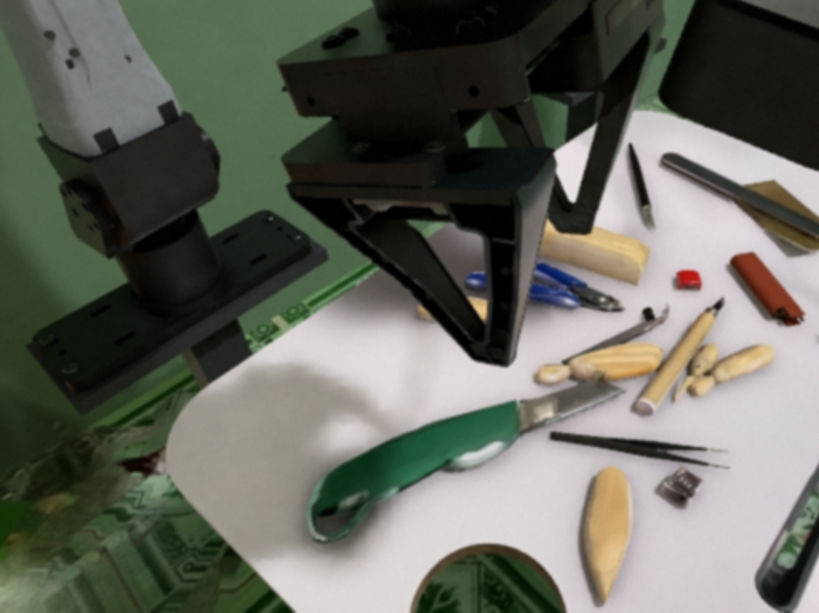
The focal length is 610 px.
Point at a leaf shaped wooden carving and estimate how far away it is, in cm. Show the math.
Position in the image: (607, 518)
Edge pixels: (597, 589), (617, 468)
Size in the image = sqrt((617 - 597)^2 + (589 - 468)^2) = 123 px
Physical size: about 6.8 cm
Depth = focal length * physical size / size in the image = 610 * 6.8 / 123 = 33.7 cm
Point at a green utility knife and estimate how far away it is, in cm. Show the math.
Position in the image: (398, 460)
Edge pixels: (444, 418), (470, 467)
Size in the image = sqrt((470 - 444)^2 + (467 - 418)^2) = 55 px
Physical size: about 3.5 cm
Depth = focal length * physical size / size in the image = 610 * 3.5 / 55 = 38.8 cm
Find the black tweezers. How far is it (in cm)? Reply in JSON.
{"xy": [616, 443], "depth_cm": 37.1}
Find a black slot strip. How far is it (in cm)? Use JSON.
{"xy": [798, 532], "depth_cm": 33.9}
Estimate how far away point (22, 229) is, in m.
0.55
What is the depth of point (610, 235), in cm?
48.5
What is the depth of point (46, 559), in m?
0.59
